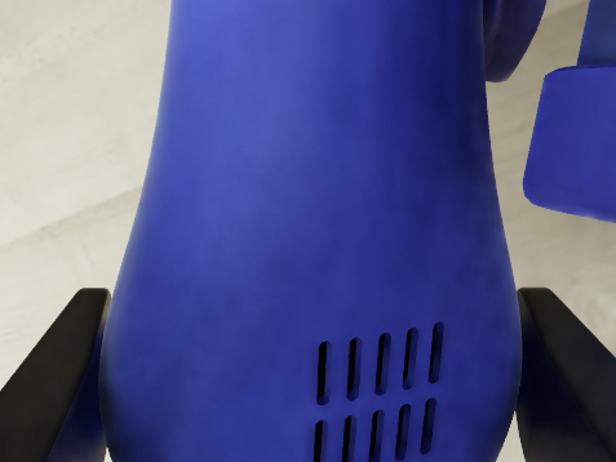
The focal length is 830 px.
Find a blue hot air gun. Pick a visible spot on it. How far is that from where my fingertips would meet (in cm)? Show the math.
Where the fingertips would meet: pixel (297, 311), depth ≈ 11.8 cm
Blue hot air gun: pixel (261, 408), depth ≈ 8.9 cm
Forward = object depth − fingertip depth = 8.9 − 11.8 = -2.9 cm
Right of the fingertips ≈ -0.5 cm
Down from the fingertips ≈ 0.7 cm
Straight-line distance = √(forward² + right² + down²) = √((-2.9)² + (-0.5)² + 0.7²) = 3.0 cm
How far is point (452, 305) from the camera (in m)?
0.09
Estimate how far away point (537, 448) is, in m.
0.11
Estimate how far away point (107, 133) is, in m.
0.24
